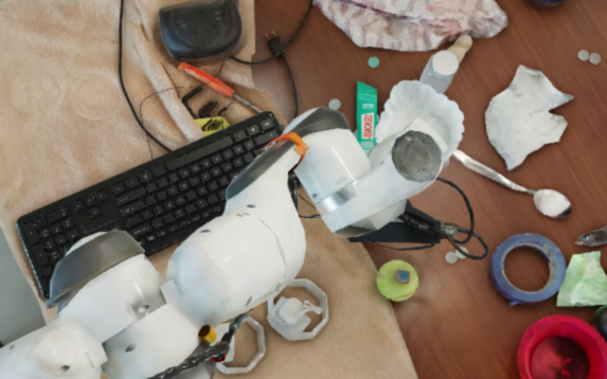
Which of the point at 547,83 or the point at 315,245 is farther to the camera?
the point at 547,83

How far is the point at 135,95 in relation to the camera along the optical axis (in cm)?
171.0

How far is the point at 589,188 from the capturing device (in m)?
1.758

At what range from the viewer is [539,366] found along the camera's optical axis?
1668mm

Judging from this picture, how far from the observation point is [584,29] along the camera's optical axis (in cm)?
182.9

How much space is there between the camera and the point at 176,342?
1.111 meters

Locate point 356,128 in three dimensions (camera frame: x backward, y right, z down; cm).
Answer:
(-174.5, 8.7, -10.1)

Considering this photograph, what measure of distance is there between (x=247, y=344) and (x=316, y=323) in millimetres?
113

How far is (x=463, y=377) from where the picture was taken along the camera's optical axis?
1663mm

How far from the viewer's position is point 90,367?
109.0 centimetres

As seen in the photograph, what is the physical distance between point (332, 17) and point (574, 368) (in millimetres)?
691

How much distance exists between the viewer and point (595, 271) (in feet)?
5.624

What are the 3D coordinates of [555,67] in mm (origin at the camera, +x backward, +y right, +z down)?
(-1806, 427, -209)

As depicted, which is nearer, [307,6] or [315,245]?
[315,245]

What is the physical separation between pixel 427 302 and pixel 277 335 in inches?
9.68

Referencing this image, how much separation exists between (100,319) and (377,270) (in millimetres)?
678
